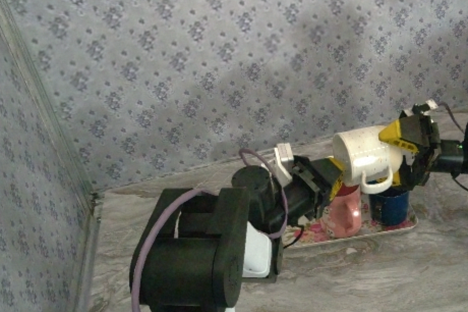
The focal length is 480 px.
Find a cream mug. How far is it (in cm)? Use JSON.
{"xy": [377, 161], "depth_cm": 75.1}
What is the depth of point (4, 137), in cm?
87.3
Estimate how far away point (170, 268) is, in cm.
42.5
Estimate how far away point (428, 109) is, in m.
0.828
